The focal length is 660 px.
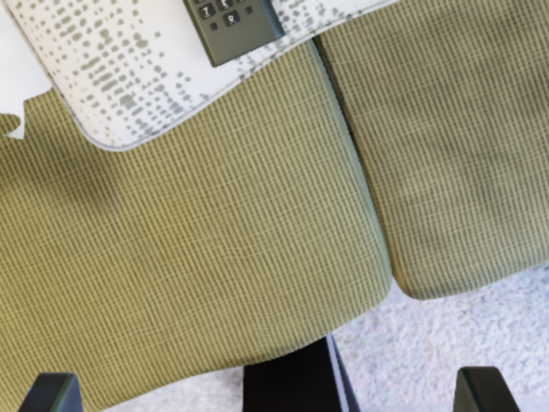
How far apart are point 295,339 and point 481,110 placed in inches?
11.21

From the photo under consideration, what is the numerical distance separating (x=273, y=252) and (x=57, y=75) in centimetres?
25.3

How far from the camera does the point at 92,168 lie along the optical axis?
0.617 meters

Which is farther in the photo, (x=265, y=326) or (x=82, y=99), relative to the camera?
(x=265, y=326)

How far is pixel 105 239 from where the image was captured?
0.631 metres

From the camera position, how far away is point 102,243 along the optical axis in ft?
2.072

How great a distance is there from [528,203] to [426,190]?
98 millimetres

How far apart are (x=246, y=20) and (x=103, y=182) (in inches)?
9.94

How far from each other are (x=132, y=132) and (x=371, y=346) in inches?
29.19

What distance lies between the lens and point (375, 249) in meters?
0.637

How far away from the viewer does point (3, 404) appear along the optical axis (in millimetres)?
668

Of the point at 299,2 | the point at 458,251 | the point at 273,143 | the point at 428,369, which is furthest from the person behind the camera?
the point at 428,369

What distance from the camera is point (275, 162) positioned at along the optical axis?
23.86 inches

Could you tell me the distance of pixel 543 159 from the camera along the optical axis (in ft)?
2.041

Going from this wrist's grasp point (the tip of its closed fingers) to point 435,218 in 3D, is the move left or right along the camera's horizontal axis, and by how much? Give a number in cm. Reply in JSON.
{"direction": "right", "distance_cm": 15.6}

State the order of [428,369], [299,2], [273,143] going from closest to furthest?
[299,2], [273,143], [428,369]

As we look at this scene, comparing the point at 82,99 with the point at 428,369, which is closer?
the point at 82,99

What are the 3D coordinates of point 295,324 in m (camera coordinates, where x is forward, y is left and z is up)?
(0.649, -0.020, -0.116)

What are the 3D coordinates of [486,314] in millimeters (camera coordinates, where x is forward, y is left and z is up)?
(1110, -357, -181)

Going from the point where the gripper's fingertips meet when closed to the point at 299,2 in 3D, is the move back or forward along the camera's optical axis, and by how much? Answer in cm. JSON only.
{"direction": "forward", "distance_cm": 32.1}

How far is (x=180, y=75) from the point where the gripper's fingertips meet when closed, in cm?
36.8

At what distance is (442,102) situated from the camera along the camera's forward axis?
62.1 cm

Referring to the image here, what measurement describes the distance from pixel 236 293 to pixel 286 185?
0.117m

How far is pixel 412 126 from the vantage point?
0.627 metres

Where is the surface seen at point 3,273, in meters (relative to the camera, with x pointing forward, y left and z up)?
(0.636, 0.263, -0.066)

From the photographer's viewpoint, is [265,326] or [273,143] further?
[265,326]

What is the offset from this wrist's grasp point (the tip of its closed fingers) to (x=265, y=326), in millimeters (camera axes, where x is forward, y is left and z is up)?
(514, 8, -82)
